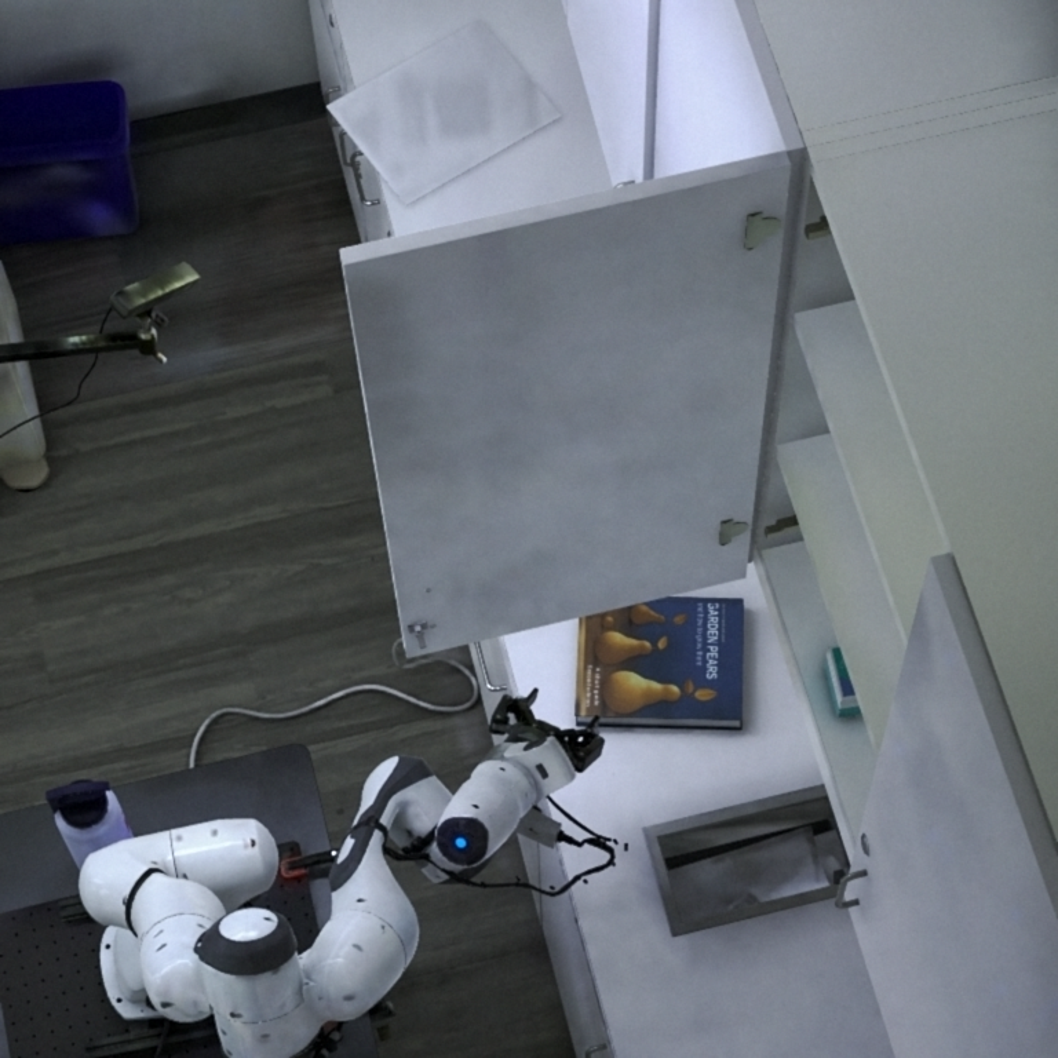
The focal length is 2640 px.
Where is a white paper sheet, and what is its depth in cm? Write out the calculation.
Position in the image: (470, 119)
Edges: (366, 155), (519, 67)
Apparent size = sqrt((519 - 366)^2 + (155 - 67)^2) = 177 px
Real size: about 29.7 cm
Depth = focal length * real size / apparent size = 2640 * 29.7 / 177 = 443.0 cm
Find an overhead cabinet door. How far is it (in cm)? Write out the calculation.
Position in the image: (514, 383)
Edges: (372, 454), (768, 365)
Apparent size = sqrt((768 - 372)^2 + (454 - 365)^2) = 406 px
Real size: about 44.1 cm
Depth = focal length * real size / apparent size = 2640 * 44.1 / 406 = 286.8 cm
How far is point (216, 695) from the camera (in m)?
4.75
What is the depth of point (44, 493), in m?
4.94
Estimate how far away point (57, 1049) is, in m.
3.68
